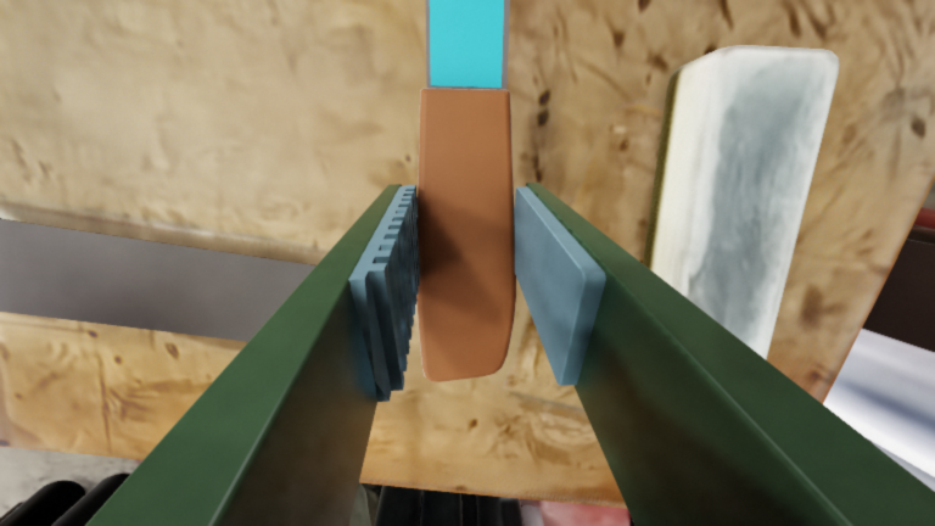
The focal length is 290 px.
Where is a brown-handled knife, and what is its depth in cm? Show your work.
Location: (452, 144)
Opposite edges: (417, 191), (513, 191)
Apparent size = 513 - 417 = 96 px
Real size ≈ 2.5 cm
Depth = focal length × real size / apparent size = 290 × 2.5 / 96 = 7.6 cm
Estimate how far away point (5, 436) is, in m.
0.190
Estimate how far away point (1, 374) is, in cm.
18.1
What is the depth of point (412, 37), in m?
0.152
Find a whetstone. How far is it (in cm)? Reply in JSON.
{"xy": [706, 203], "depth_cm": 14.5}
